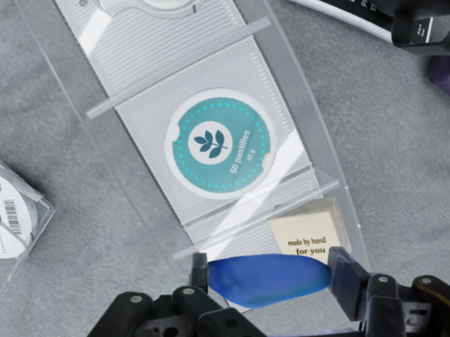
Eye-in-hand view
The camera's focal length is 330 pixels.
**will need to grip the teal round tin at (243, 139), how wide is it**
~77mm

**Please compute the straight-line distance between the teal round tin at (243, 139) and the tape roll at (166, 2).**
~102mm

